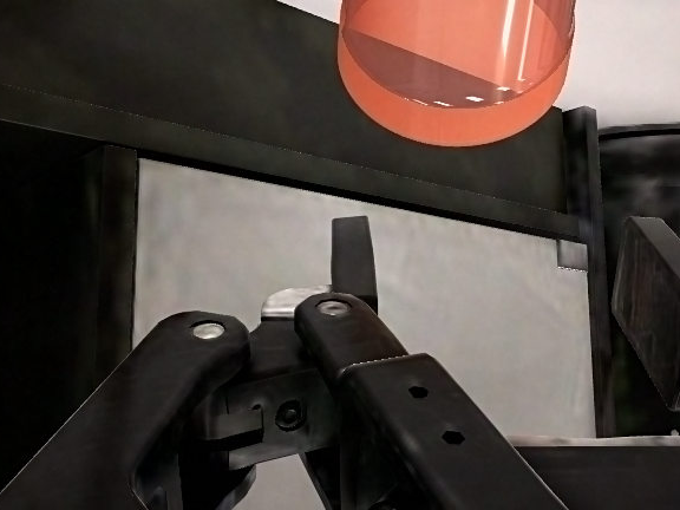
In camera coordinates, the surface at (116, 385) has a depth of 4.1 inches.
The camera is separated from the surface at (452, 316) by 15.1 inches.
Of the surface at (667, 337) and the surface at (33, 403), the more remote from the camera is the surface at (33, 403).
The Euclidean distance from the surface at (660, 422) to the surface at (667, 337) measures 14.8 inches.
